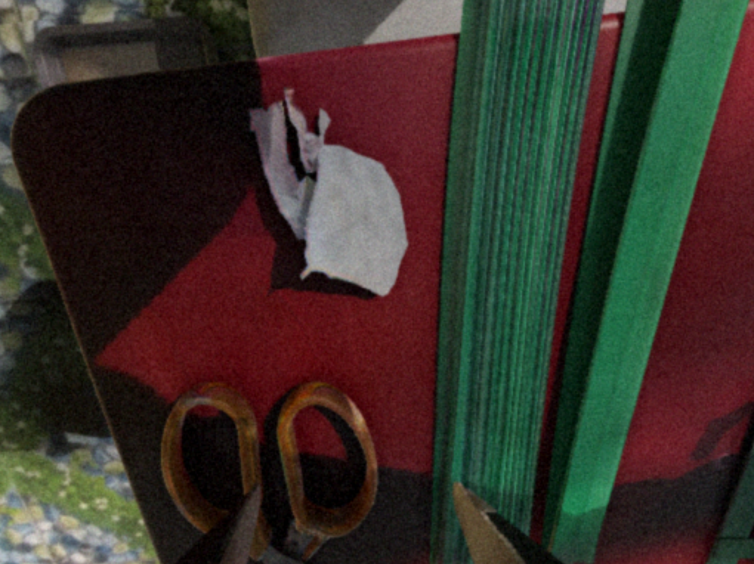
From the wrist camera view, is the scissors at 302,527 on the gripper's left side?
Yes.
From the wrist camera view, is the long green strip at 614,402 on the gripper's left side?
No.
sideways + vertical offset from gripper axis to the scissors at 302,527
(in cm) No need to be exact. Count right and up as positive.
-2, -10
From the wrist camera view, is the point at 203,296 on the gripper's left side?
Yes.
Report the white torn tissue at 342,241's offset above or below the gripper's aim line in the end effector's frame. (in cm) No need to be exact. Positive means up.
5
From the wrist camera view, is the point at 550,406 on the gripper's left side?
No.
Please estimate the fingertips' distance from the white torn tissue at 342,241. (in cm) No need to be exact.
8
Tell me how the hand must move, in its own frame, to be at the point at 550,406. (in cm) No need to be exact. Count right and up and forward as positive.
10, -3, 11
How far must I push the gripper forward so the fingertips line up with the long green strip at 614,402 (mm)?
100
